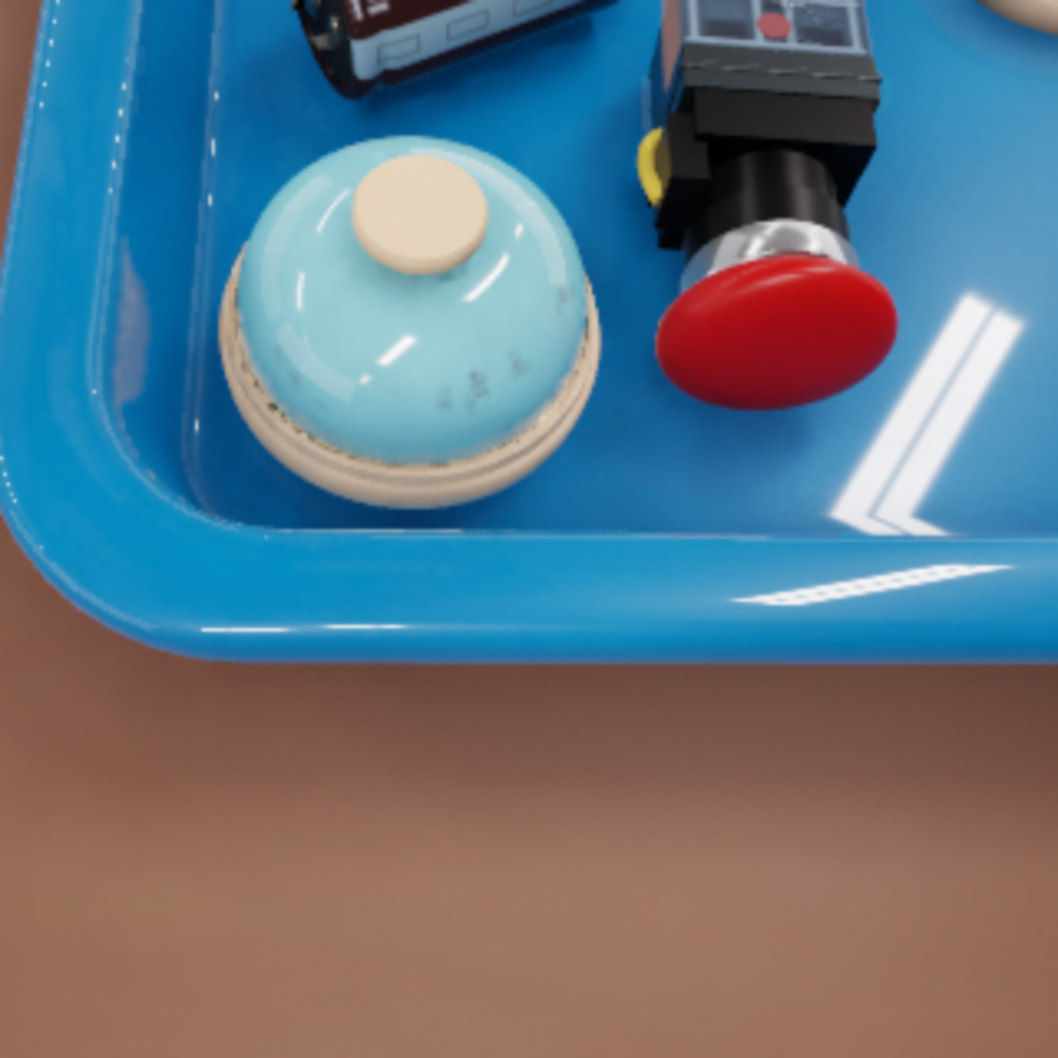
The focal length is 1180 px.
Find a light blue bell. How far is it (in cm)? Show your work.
Location: (381, 381)
Endpoints: (246, 241), (581, 409)
Apparent size = √((581 - 246)² + (409 - 241)²) = 375 px
Real size ≈ 6.2 cm
Depth = focal length · real size / apparent size = 1180 · 6.2 / 375 = 19.5 cm
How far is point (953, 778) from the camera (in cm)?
19.4
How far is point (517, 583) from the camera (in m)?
0.162
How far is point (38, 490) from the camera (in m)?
0.163
